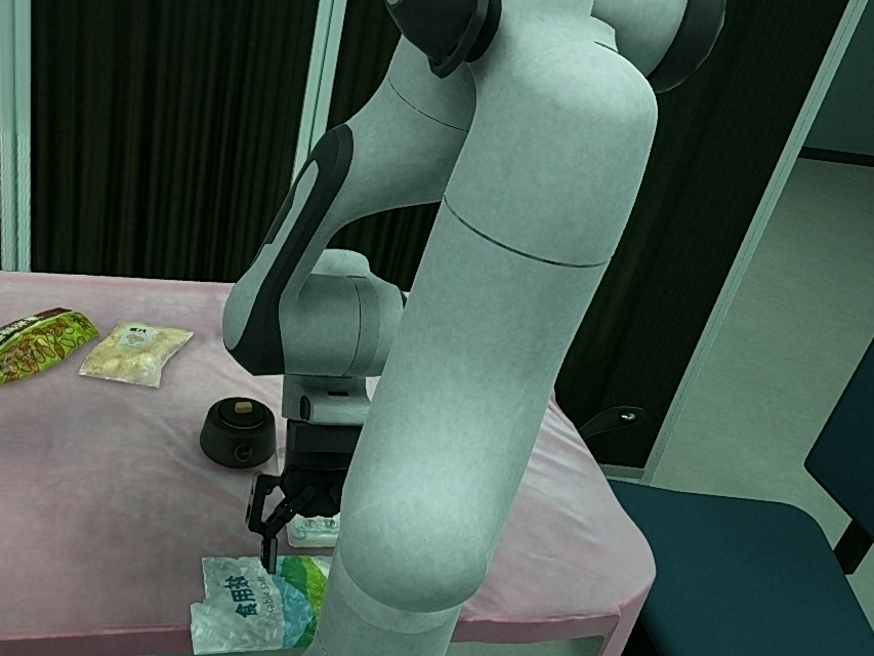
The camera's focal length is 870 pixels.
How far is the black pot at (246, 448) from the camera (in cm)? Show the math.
Real span ≈ 9.3 cm
Edges: (200, 433), (275, 433)
Span in pixels = 275 - 200 = 75 px
Depth = focal length · real span / span in pixels = 870 · 9.3 / 75 = 107.9 cm
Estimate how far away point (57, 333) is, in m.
1.216
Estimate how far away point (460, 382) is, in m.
0.534
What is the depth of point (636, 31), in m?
0.518
